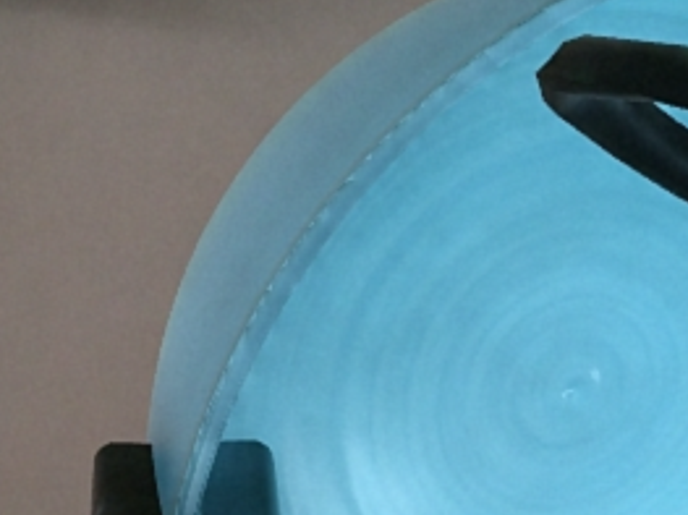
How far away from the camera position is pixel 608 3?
21.6 cm

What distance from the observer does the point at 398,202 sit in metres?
0.215

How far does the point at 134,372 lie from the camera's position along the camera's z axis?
1.342ft

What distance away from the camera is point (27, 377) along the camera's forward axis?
15.37 inches

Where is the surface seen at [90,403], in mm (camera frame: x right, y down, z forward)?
(-50, 29, 406)

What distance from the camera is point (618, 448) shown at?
0.234m

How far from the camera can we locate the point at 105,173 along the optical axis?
1.235ft

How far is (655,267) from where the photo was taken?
228 mm

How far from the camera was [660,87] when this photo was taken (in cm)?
10.3

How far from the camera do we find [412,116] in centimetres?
16.3
